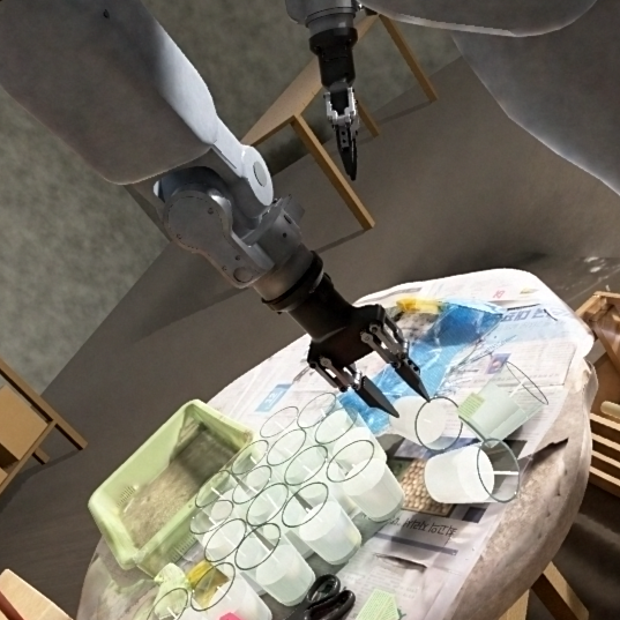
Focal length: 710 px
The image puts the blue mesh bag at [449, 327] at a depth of 113.8 cm.
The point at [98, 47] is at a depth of 46.3 cm.
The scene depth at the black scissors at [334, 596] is 78.4 cm.
